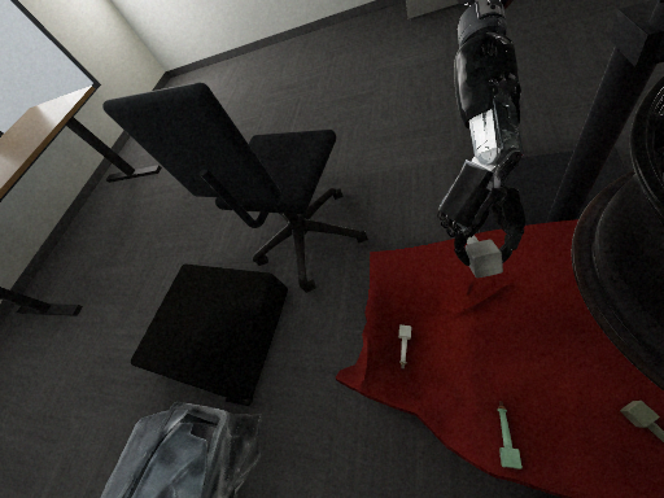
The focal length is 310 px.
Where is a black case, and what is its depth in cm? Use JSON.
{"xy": [183, 339], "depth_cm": 143.6}
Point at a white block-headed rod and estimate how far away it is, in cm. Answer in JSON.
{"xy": [481, 253], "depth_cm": 47.3}
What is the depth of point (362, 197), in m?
1.763
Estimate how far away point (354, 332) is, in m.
1.366
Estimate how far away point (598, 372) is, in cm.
80.8
